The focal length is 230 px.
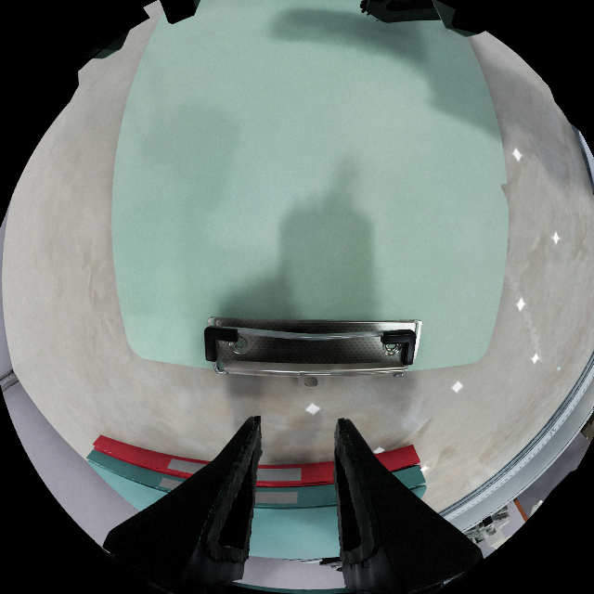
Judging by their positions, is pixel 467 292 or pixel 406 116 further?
pixel 467 292

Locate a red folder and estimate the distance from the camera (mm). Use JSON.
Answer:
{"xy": [139, 459], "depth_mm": 129}

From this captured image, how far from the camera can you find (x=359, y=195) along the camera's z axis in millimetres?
85

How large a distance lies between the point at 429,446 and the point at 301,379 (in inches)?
5.10

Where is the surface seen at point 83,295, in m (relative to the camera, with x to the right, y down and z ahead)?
(-0.146, -0.001, 0.106)

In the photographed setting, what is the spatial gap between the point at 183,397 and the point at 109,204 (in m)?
0.125

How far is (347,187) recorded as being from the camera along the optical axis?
84 millimetres

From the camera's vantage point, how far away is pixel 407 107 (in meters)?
0.071

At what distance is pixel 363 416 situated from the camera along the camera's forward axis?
11.9 centimetres

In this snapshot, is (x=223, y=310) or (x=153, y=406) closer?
(x=223, y=310)

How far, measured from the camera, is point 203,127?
0.255 feet

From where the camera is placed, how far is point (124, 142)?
3.06 inches

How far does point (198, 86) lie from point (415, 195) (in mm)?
119

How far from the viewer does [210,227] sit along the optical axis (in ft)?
0.296

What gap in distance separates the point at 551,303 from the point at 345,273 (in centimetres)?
18.0

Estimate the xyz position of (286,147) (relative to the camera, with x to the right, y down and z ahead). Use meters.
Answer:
(-0.004, -0.063, 0.080)

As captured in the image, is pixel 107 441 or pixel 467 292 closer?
pixel 467 292

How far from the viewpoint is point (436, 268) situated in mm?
91
